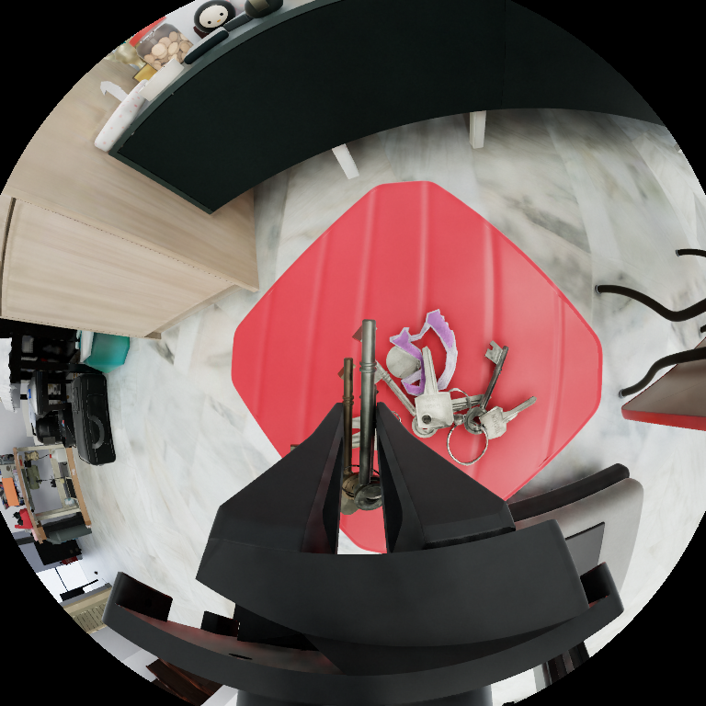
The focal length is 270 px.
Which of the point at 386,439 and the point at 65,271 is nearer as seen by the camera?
the point at 386,439

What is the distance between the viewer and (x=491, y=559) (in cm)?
3.2

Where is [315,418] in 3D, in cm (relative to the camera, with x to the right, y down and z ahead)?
(-3.1, 5.5, 21.5)

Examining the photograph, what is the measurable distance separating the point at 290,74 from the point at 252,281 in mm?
586

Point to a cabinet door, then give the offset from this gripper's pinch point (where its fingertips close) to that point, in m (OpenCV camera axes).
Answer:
(90, 291), offset (-0.698, -0.188, 0.330)

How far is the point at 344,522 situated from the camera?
201mm

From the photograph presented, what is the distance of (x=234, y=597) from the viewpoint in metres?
0.028

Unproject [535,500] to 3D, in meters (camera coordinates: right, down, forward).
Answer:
(0.406, 0.328, 0.431)

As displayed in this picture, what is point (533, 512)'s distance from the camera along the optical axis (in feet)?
1.333

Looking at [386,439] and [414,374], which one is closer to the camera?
[386,439]

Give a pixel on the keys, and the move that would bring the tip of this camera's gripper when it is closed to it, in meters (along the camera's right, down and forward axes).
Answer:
[353, 494], offset (-0.003, 0.043, 0.002)

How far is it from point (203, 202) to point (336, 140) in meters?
0.371

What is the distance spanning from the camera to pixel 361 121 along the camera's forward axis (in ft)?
1.380

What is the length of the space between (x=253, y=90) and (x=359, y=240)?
1.398 feet

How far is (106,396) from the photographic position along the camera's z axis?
3.672ft

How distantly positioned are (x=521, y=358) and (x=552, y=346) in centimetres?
2.8

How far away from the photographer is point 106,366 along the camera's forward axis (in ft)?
3.343

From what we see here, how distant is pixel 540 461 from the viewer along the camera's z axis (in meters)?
0.157

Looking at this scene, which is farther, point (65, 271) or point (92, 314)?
point (92, 314)
